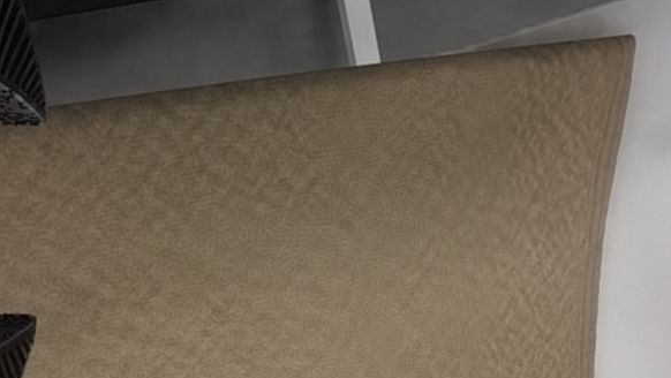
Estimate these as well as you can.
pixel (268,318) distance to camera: 33 centimeters.
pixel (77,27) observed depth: 101 centimeters.
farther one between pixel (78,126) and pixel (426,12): Pixel (426,12).
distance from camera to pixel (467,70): 34 centimeters.
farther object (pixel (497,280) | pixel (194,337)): Pixel (497,280).
